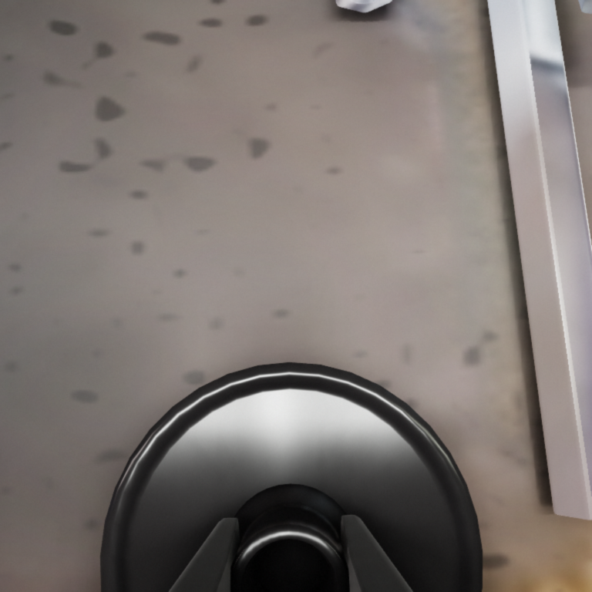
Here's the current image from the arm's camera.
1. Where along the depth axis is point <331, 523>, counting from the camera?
10.9 centimeters
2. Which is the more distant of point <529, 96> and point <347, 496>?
point <529, 96>
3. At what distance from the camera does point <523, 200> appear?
14.5 centimeters
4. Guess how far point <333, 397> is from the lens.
11.7 centimeters
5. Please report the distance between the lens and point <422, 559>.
11.1 centimeters
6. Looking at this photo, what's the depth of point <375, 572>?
8.1 centimeters
